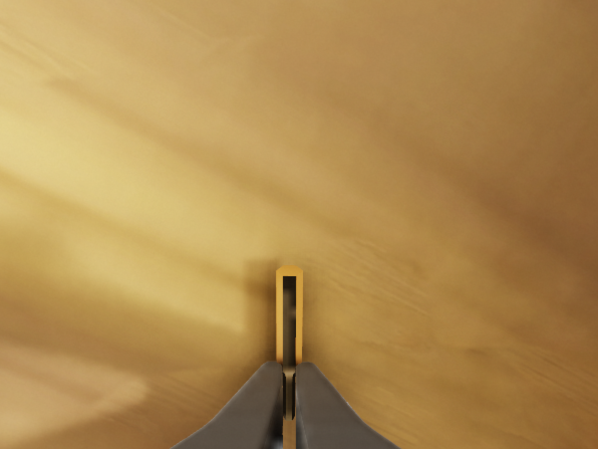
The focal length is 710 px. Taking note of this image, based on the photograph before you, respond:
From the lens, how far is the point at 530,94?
0.339 feet

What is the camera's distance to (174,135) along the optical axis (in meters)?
0.105

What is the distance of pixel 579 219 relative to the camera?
0.111 meters

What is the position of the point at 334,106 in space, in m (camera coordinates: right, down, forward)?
(0.005, -0.017, 0.103)

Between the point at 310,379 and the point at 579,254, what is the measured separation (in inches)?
1.87

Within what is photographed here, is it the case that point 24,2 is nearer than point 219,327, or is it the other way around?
point 24,2

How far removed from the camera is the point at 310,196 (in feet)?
0.358

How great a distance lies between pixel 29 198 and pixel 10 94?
0.016 m

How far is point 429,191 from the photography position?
10.9 centimetres

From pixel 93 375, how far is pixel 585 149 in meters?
0.087

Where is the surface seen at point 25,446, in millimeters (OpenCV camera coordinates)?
(-49, 40, 127)

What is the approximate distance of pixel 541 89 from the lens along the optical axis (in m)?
0.103

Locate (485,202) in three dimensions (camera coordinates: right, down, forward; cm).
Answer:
(2.9, -0.3, 11.0)

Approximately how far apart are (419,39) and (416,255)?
1.33 inches

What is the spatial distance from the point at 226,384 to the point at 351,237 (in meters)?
0.035

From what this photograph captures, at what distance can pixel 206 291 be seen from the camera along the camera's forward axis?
0.378 feet

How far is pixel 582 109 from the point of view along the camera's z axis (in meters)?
0.104

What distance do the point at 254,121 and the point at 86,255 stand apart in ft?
0.114

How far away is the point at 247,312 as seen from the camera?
117 mm
